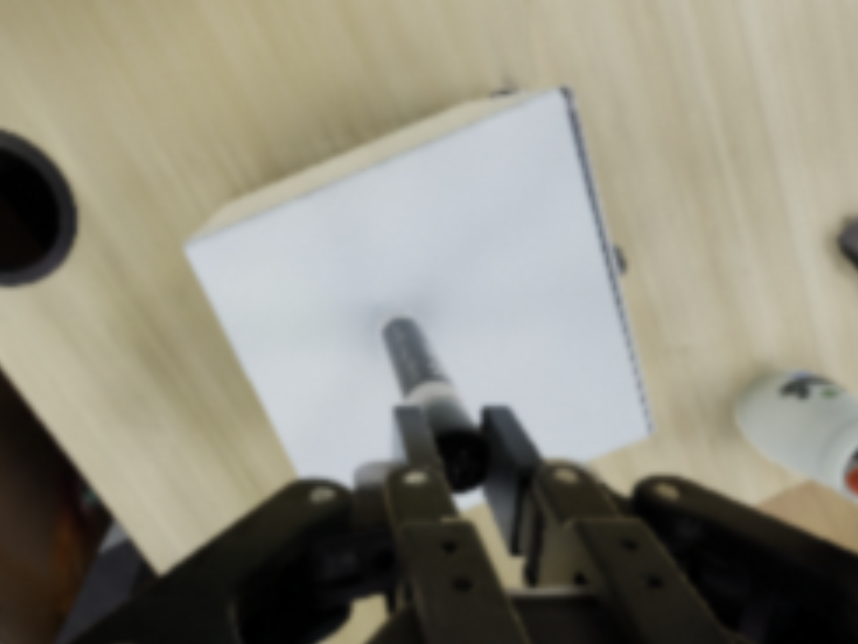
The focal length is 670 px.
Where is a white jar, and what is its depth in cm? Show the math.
Location: (810, 446)
Edge pixels: (805, 475), (847, 392)
Size in the image = sqrt((847 - 805)^2 + (475 - 392)^2) = 93 px
Physical size: about 6.1 cm
Depth = focal length * physical size / size in the image = 670 * 6.1 / 93 = 43.9 cm
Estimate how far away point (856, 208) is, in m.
0.46
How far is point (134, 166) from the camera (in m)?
0.40
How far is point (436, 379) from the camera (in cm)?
19.4
